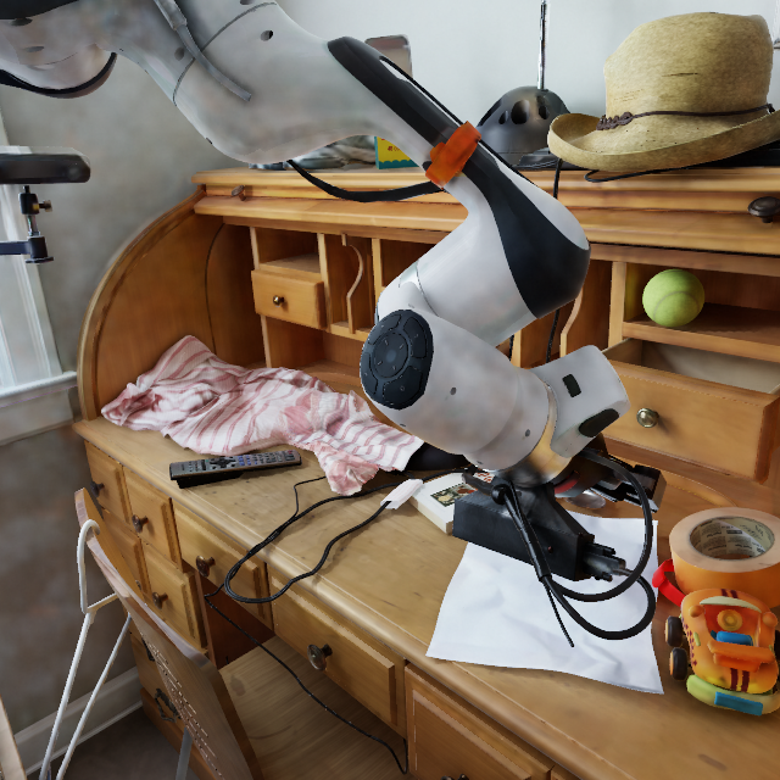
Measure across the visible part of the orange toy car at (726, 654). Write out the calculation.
Actual span ≈ 10.8 cm
Edge pixels: (703, 589), (748, 712)
Span in pixels = √((748 − 703)² + (712 − 589)²) = 131 px
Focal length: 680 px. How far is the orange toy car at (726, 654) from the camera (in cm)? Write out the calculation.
Depth = focal length × actual span ÷ span in pixels = 680 × 10.8 ÷ 131 = 56.1 cm
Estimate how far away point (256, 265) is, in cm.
134.3
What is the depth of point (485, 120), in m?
0.996
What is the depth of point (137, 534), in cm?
124.1
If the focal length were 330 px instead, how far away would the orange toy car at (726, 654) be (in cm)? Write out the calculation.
Depth = focal length × actual span ÷ span in pixels = 330 × 10.8 ÷ 131 = 27.2 cm
